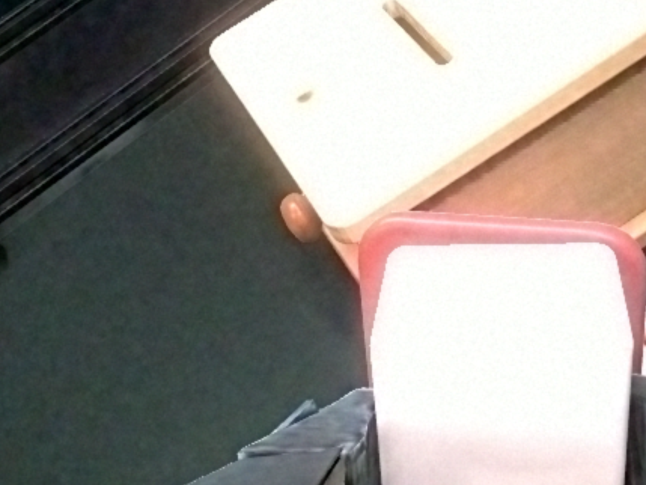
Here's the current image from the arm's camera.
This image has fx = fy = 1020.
Would you say the surface at 467,42 sits under 20 cm away from the camera?
nope
I need the actual distance from the wooden box at 479,91 to the surface at 339,336, not the on-screen one. In cm, please.
15.1
Give the depth of the surface at 339,336 relative to the camera. In cm, please.
48.6
Estimate the distance from the camera to the surface at 475,204. In cm, please.
40.1
